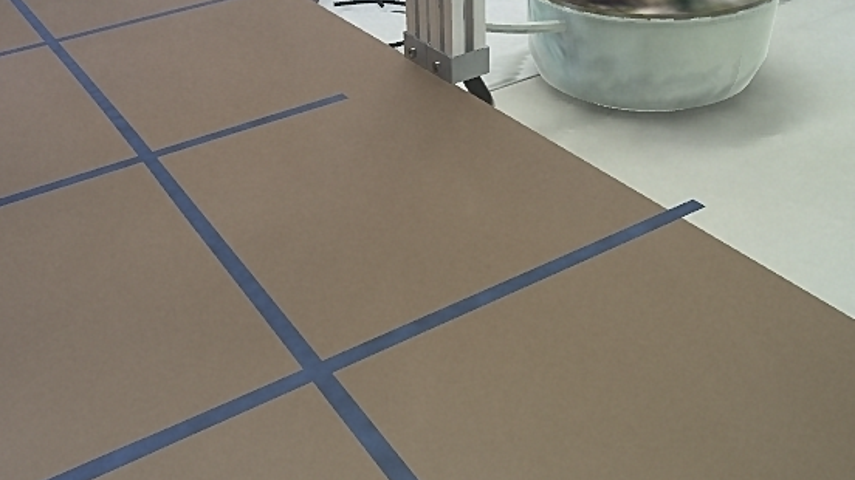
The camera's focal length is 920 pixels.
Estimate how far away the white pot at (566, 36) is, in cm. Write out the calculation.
True size ≈ 19.3 cm
Edges: (526, 39), (769, 44)
Size in the image = √((769 − 526)² + (44 − 39)²) = 243 px
Depth = focal length × true size / size in the image = 920 × 19.3 / 243 = 73.1 cm
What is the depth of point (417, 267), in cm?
47.6
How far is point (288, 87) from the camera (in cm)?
68.2
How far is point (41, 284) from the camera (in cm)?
48.5
